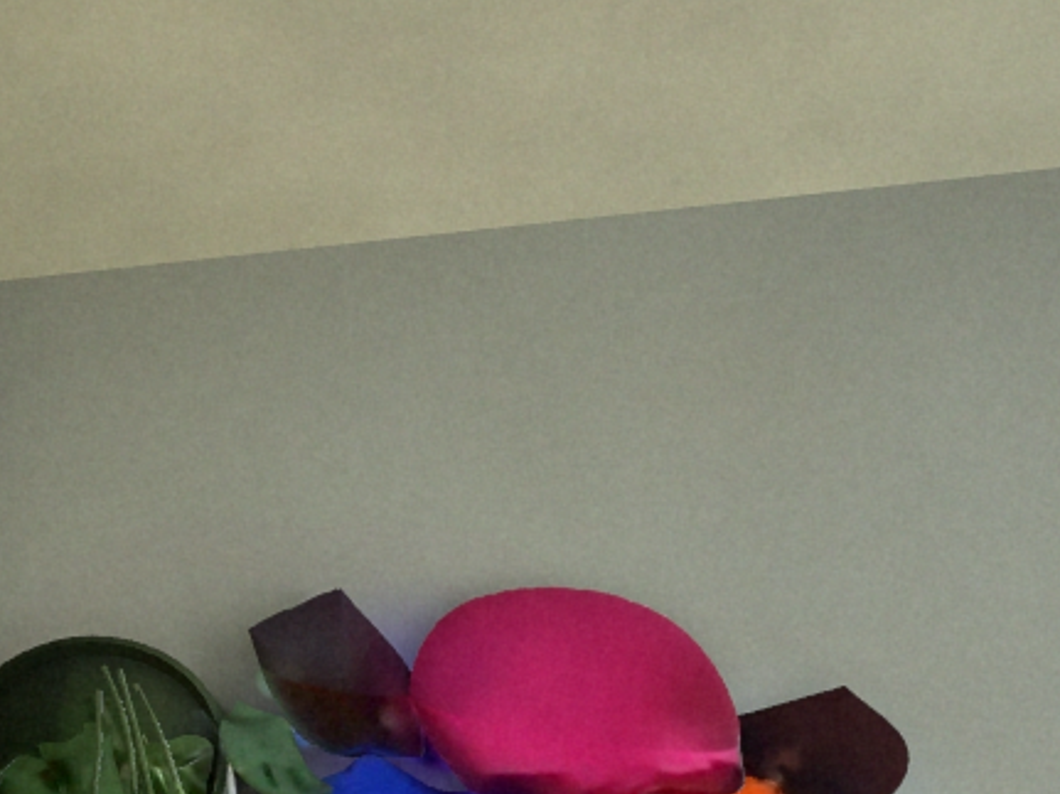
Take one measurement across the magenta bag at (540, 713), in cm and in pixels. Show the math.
Physical size ≈ 25.0 cm
Edges: (430, 741), (717, 670)
Size in the image = √((717 − 430)² + (741 − 670)²) = 296 px
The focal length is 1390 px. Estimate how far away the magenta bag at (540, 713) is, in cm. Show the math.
Depth = focal length × physical size ÷ size in the image = 1390 × 25.0 ÷ 296 = 117.4 cm
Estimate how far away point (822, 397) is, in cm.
133.1
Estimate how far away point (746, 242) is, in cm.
140.8
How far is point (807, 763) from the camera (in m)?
1.150
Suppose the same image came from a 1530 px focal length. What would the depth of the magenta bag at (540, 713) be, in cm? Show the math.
Depth = focal length × physical size ÷ size in the image = 1530 × 25.0 ÷ 296 = 129.2 cm
